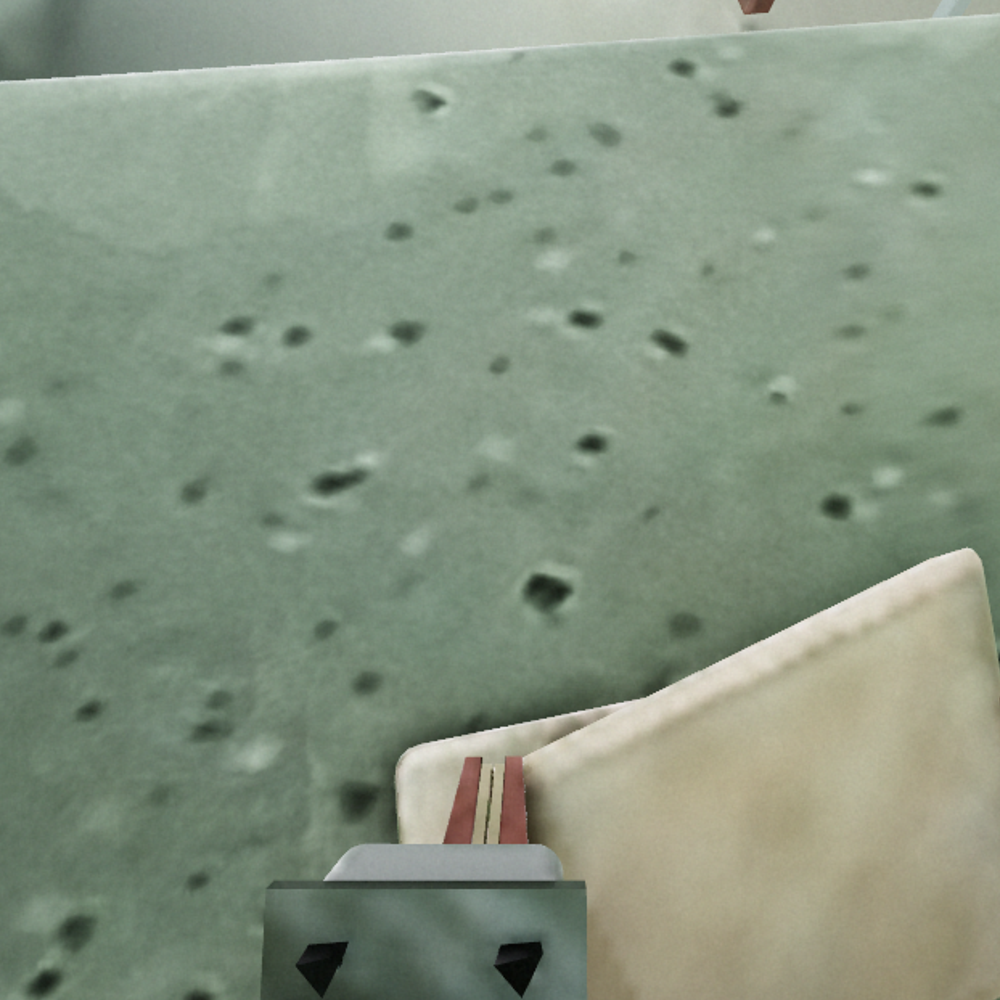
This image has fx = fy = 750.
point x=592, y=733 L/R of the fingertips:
right
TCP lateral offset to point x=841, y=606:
8.1 cm right
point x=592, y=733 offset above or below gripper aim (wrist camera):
1.3 cm up
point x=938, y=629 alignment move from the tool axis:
10.1 cm right, 2.7 cm up
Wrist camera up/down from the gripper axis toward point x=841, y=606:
up
